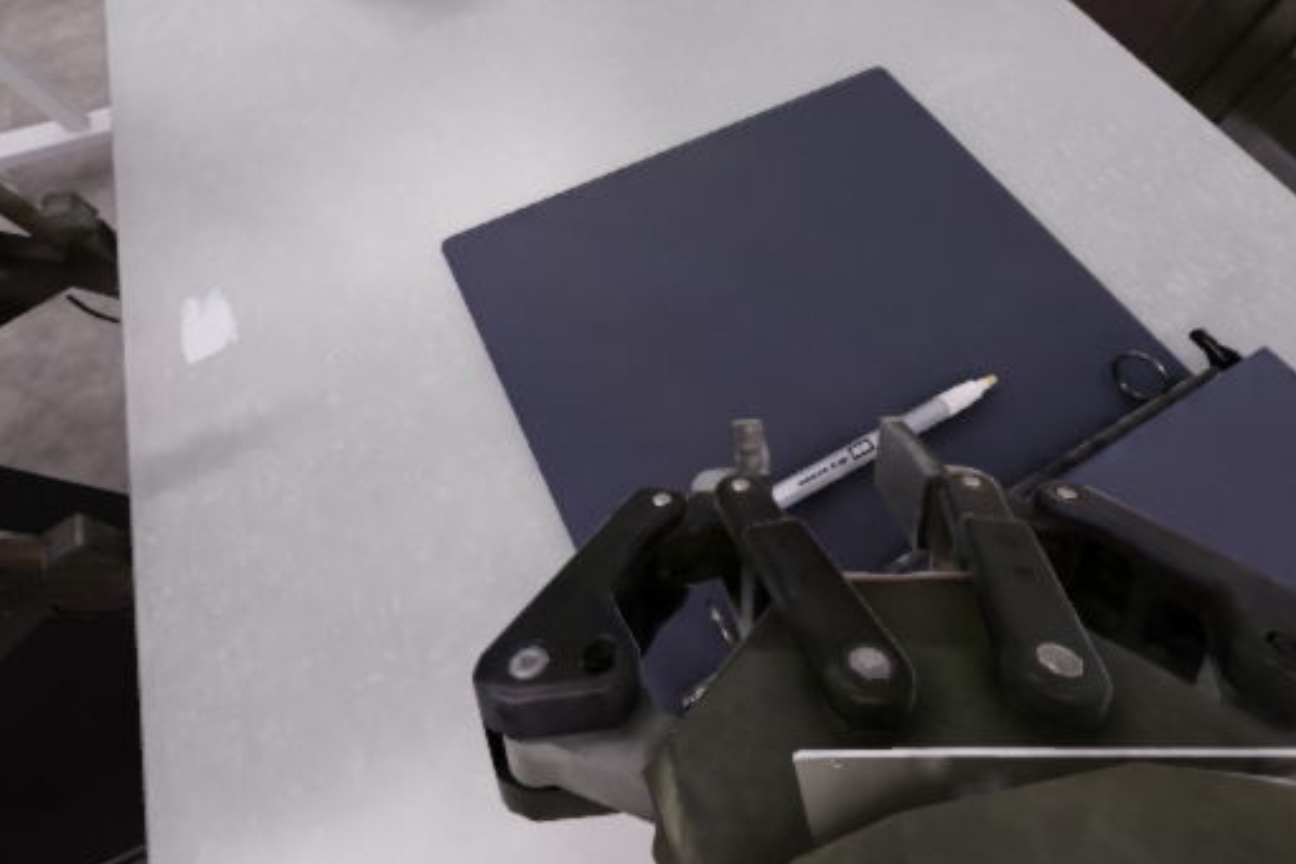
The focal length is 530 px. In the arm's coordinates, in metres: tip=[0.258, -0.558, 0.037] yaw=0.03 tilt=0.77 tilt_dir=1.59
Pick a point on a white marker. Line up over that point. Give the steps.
White marker: pixel (806, 479)
Going straight down, the gripper lands at: (790, 488)
Gap right in the image ≈ 0.007 m
Gap up in the image ≈ 0.004 m
Image right, in the arm's axes = (cos(yaw), sin(yaw)) = (cos(0.03), sin(0.03)) = (1.000, 0.030)
Image up, in the arm's axes = (-sin(yaw), cos(yaw)) = (-0.030, 1.000)
Move = gap right · image right + gap up · image up = 0.007 · (1.000, 0.030) + 0.004 · (-0.030, 1.000) = (0.007, 0.004) m
Target = tip + move = (0.258, -0.558) + (0.007, 0.004) = (0.265, -0.554) m
Length of the move = √(0.007² + 0.004²) = 0.008 m
Lined up to begin with (within 0.02 m)? 0.008 < 0.02, so yes
